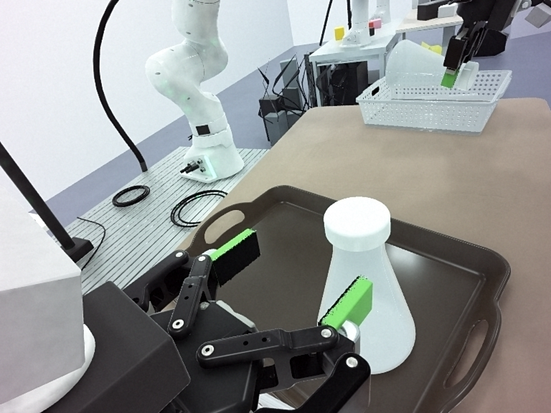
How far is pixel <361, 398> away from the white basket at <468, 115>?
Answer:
68.6 centimeters
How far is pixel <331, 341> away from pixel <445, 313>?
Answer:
27.5 centimeters
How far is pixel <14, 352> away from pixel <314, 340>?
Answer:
11.9 centimeters
